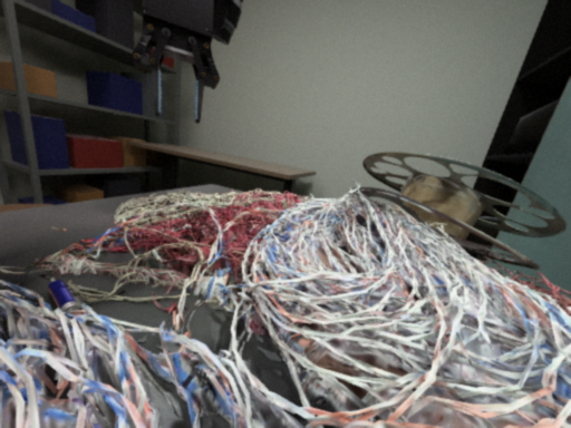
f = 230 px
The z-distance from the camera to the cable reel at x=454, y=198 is 0.324 metres.
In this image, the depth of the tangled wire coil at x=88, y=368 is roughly 0.113 metres.
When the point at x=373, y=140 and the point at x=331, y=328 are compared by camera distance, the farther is the point at x=373, y=140.
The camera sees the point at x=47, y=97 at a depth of 1.272 metres.
